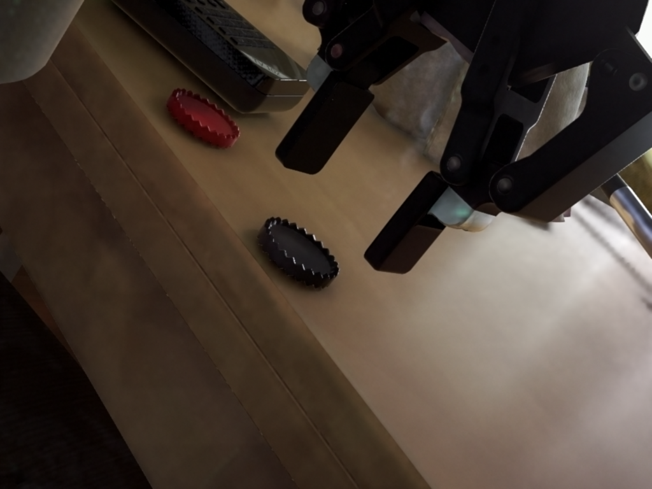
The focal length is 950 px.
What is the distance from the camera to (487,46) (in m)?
0.28

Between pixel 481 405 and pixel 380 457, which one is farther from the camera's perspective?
pixel 481 405

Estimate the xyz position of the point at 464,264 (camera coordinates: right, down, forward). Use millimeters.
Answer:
(68, 10, 467)

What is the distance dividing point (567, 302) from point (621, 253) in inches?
9.22

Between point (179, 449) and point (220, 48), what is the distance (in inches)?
6.96

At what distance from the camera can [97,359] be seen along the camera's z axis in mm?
391

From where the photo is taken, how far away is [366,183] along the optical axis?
0.47 metres

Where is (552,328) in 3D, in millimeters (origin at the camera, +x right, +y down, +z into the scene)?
(113, 42, 472)

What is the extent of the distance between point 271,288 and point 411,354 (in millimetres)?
60

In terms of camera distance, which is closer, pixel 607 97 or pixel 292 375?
pixel 607 97

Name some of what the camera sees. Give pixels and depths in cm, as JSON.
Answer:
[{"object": "small dark disc", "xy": [318, 272], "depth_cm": 33.1}, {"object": "black remote control", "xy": [231, 66], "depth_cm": 42.1}, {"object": "red token", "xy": [201, 123], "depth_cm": 38.2}]

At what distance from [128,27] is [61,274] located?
11.8cm

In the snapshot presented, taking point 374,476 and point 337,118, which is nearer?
point 374,476

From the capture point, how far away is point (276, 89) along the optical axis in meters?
0.43

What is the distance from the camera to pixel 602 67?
0.27m

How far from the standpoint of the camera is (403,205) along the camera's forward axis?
304mm

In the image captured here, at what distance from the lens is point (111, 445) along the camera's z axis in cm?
61.7

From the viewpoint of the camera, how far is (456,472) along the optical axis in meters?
0.29
